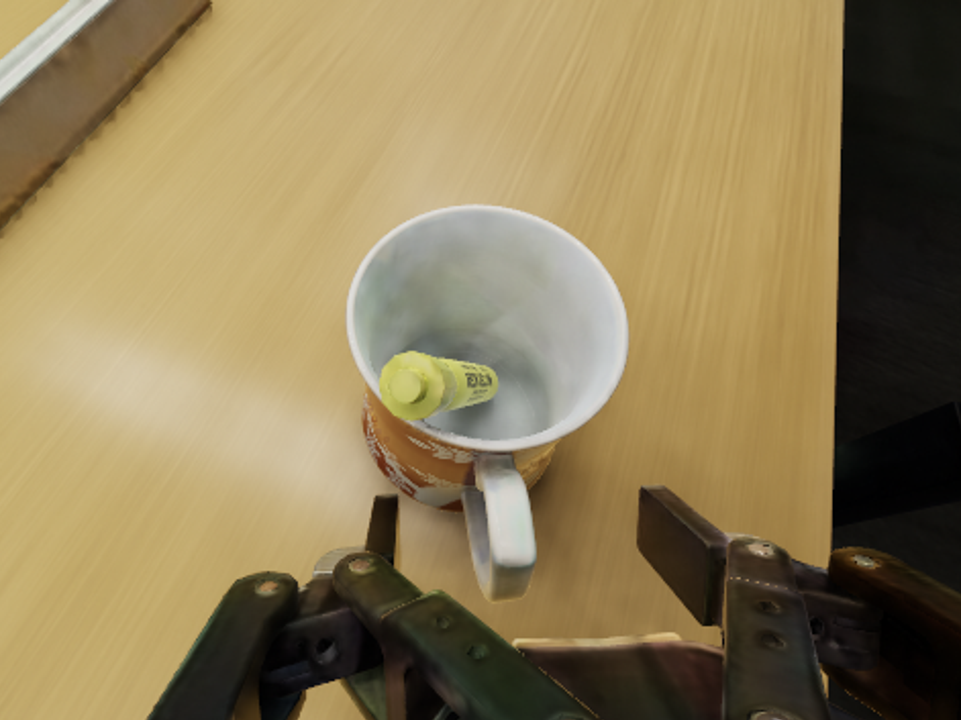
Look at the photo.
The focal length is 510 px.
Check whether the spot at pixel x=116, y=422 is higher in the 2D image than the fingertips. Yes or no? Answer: Yes.
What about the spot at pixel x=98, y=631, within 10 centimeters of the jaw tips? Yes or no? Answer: No.
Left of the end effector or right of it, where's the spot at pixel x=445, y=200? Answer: Left.
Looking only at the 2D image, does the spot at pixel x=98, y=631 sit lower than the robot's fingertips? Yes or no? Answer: Yes.
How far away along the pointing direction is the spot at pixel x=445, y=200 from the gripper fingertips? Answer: 6.6 inches more.
